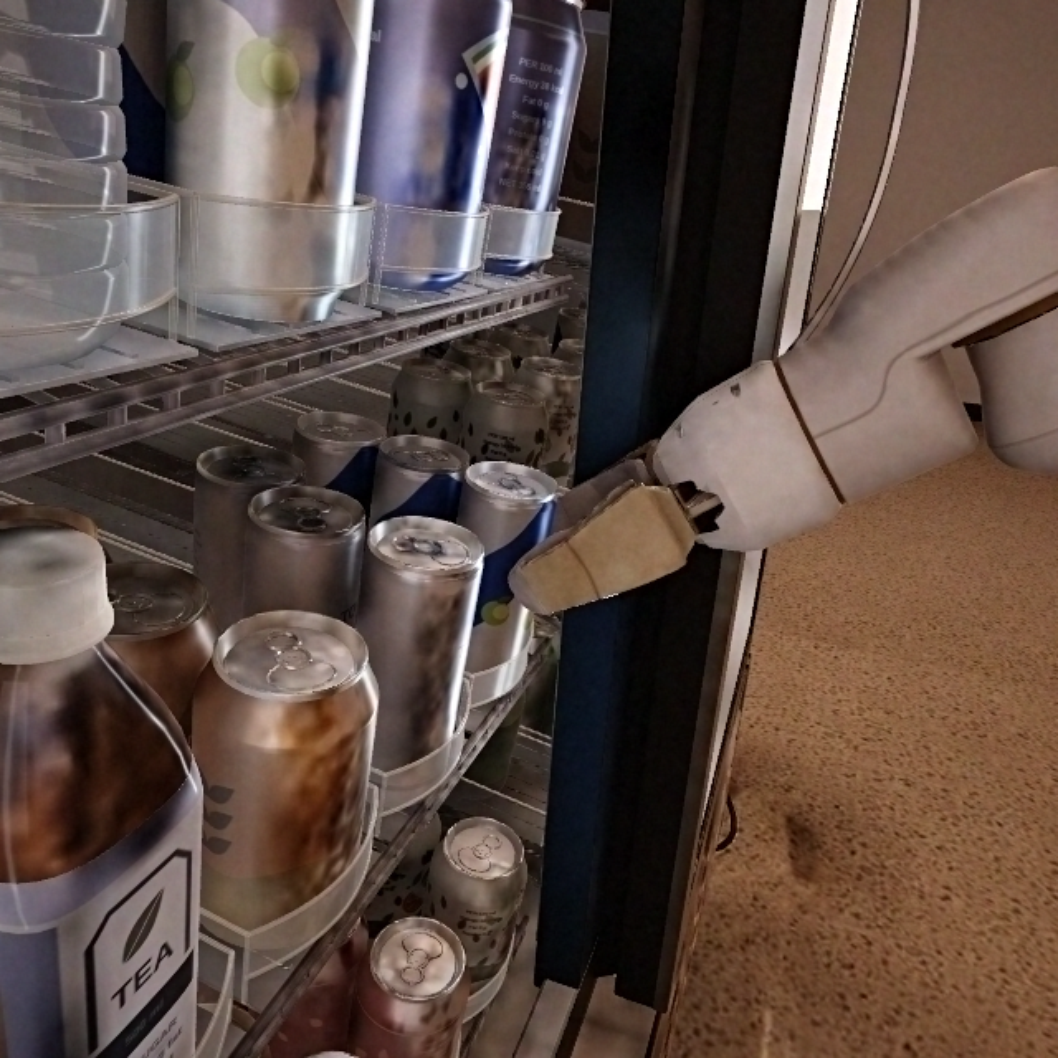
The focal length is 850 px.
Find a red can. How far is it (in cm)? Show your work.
Location: (417, 977)
Edges: (355, 981), (467, 999)
Span in the image = √((467 − 355)² + (999 − 981)²) = 113 px
Real span ≈ 6.4 cm
Depth = focal length × real span ÷ span in the image = 850 × 6.4 ÷ 113 = 48.1 cm
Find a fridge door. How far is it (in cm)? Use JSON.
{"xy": [734, 222], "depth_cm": 47.6}
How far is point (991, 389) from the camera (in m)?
0.371
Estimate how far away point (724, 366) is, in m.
0.504
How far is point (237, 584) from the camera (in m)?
0.417
